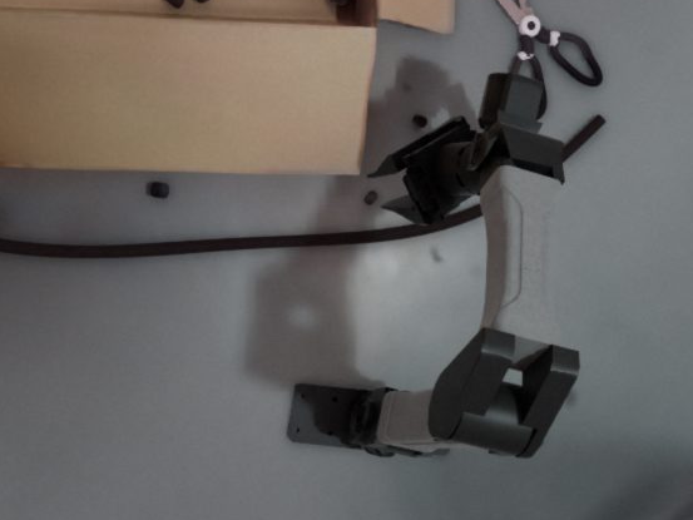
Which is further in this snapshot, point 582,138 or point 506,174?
point 582,138

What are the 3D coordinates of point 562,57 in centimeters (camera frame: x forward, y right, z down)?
(139.6, 26.2, -24.6)

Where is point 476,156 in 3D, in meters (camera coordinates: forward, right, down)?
(1.124, 0.127, -0.101)

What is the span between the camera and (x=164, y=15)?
4.209ft

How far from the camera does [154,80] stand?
1.197 m

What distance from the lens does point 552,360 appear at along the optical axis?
97.6cm

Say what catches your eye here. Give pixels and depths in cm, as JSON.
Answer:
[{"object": "long black rubber cord", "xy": [246, 244], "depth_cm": 133.5}]

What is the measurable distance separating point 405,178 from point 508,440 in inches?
13.91

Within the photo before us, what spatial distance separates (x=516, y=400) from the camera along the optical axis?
1016mm

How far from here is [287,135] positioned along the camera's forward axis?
49.27 inches

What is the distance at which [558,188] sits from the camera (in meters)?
1.079

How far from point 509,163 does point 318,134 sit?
0.263m

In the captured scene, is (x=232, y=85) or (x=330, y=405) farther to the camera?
(x=330, y=405)

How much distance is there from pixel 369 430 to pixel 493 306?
311mm

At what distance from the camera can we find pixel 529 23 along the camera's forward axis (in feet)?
4.532

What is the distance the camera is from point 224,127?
4.040 feet

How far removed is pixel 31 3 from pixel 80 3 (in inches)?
1.99

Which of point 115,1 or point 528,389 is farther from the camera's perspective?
point 115,1
